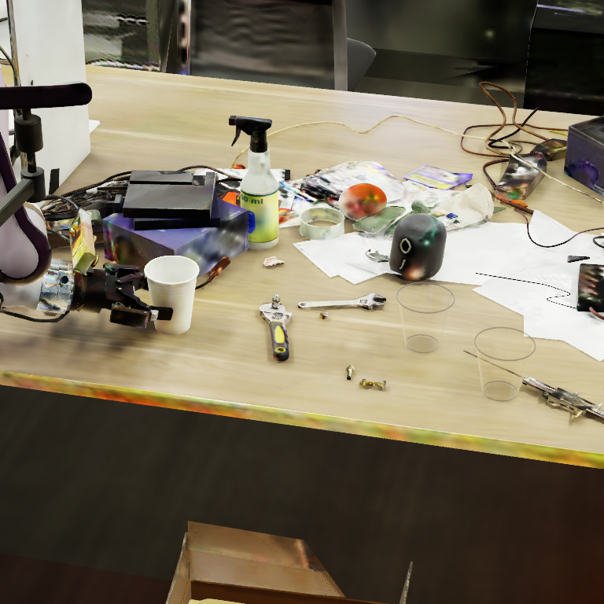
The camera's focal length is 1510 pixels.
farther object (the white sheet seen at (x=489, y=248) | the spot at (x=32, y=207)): The white sheet seen at (x=489, y=248).
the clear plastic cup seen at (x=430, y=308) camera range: 2.5 meters.
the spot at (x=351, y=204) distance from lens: 2.8 meters.
